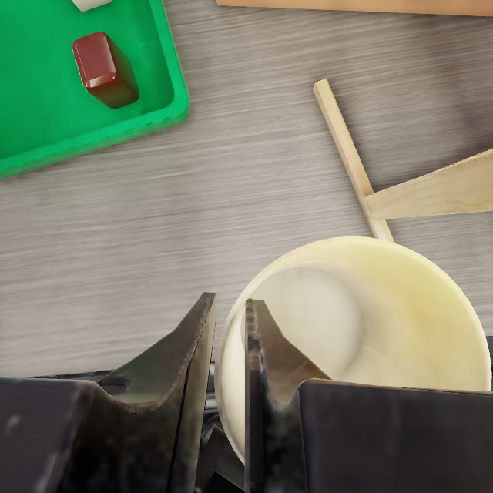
<question>Say the depth of the wooden clothes rack at column 410, row 198.
A: 9.1 cm B: 16.4 cm C: 53.0 cm D: 29.5 cm</question>
<answer>D</answer>
<question>what is distance of the dark reddish-brown block at column 114, row 79 to the camera
A: 41.6 cm B: 90.7 cm C: 197.4 cm</question>
<answer>A</answer>
<question>Identify whether the wooden clothes rack at column 410, row 198 is left or right of the gripper in the image.
A: right B: left</question>
<answer>A</answer>
<question>How far do I need to slide sideways to line up with the dark reddish-brown block at column 114, row 79?
A: 13.4 cm right B: 13.4 cm left</question>
<answer>B</answer>
